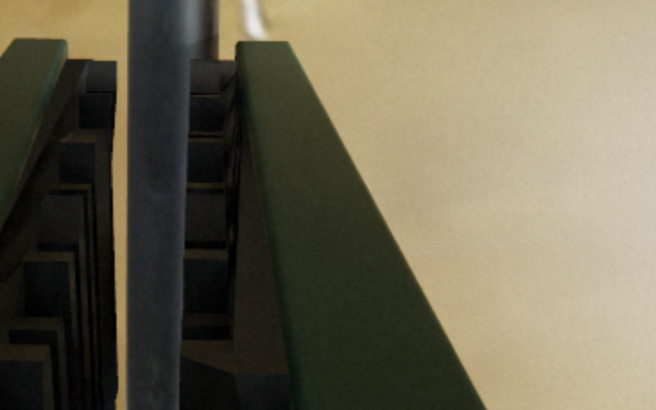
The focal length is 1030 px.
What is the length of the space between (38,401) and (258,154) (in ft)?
0.075

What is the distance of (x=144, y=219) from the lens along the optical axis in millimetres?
79

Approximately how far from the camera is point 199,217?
50mm

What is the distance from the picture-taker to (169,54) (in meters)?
0.077

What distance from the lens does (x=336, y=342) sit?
0.039 meters

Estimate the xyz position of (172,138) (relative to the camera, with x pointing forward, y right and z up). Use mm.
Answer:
(78, -12, 5)

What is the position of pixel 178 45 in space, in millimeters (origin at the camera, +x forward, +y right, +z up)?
(77, -11, 12)

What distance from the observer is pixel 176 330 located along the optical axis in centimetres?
8.0

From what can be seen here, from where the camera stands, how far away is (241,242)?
0.156 ft

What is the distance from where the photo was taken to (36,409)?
0.037m

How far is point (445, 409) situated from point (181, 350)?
1.0 cm

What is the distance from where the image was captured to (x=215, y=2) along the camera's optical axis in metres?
0.079

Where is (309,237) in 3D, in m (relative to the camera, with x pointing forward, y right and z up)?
(0.047, -0.001, -0.001)

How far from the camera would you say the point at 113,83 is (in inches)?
2.72
